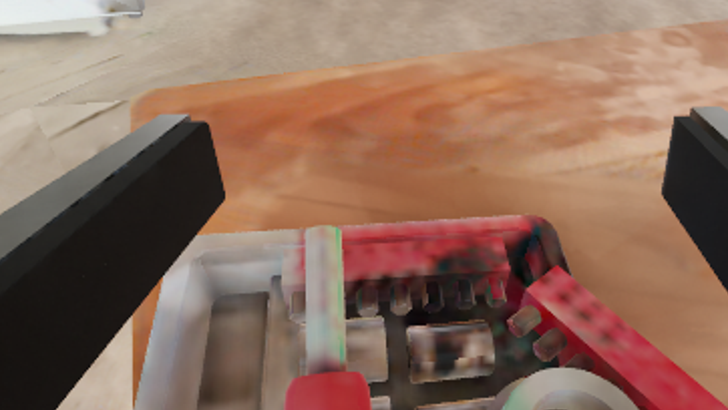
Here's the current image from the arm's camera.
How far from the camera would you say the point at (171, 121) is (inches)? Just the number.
3.3

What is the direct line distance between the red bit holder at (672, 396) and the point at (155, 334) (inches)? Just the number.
5.0

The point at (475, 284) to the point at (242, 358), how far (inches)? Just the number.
2.8

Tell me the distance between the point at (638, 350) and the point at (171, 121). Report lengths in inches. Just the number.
4.5

